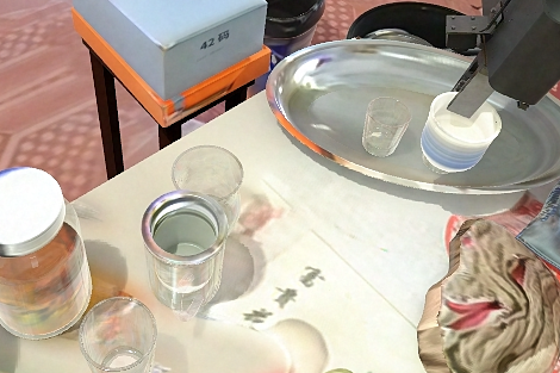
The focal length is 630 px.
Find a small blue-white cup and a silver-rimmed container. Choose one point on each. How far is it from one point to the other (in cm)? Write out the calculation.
Small blue-white cup: at (449, 144), depth ≈ 56.2 cm
Silver-rimmed container: at (178, 229), depth ≈ 59.4 cm
Gap in the image plane ≈ 25.9 cm
Depth gap = 59.4 - 56.2 = 3.2 cm
Total distance = √(gap in the image plane² + depth gap²) = √(25.9² + 3.2²) = 26.1 cm
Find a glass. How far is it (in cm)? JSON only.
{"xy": [112, 354], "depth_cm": 54.4}
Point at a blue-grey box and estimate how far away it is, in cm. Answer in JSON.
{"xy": [180, 55], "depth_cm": 72.9}
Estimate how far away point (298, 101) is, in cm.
78.1
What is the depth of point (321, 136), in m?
0.742
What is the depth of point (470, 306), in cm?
56.0
